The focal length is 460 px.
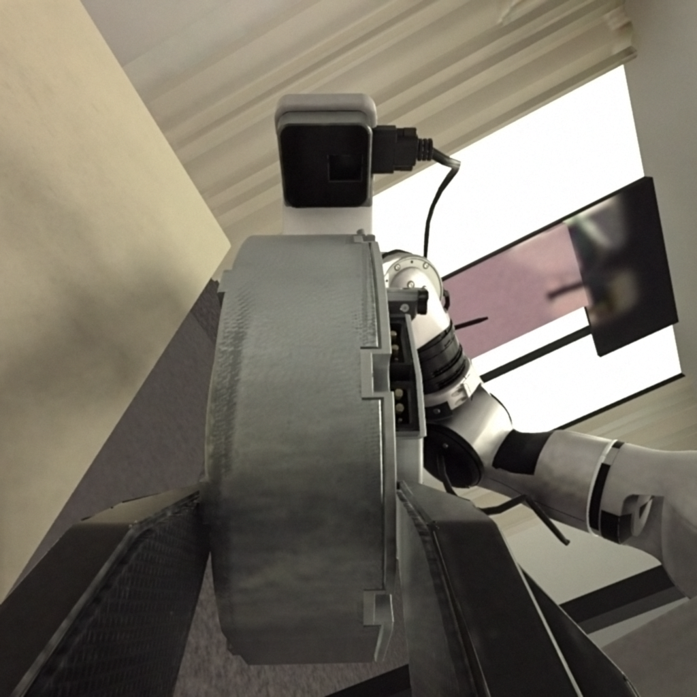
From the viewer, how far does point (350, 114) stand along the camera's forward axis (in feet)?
0.663

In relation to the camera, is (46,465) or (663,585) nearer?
(46,465)

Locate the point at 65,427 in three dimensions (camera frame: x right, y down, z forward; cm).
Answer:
(-12.0, 3.4, 19.6)

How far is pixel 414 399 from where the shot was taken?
87 mm

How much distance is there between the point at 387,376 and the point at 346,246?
1.14 inches

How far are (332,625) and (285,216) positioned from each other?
20.6 centimetres

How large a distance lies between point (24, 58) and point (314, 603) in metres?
0.395

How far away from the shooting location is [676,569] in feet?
0.909

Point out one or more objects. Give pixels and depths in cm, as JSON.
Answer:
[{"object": "motor housing", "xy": [300, 501], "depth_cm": 6.6}]

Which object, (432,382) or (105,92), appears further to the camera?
(105,92)

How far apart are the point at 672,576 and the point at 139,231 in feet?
1.419

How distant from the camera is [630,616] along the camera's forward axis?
0.763 m

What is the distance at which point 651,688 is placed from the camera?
0.189 meters

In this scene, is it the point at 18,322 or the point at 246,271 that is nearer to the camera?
the point at 246,271

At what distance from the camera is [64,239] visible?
25.7cm

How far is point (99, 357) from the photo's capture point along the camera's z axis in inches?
9.37

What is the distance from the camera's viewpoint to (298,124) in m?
0.198

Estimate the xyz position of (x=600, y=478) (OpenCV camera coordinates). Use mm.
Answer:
(164, 85, 300)
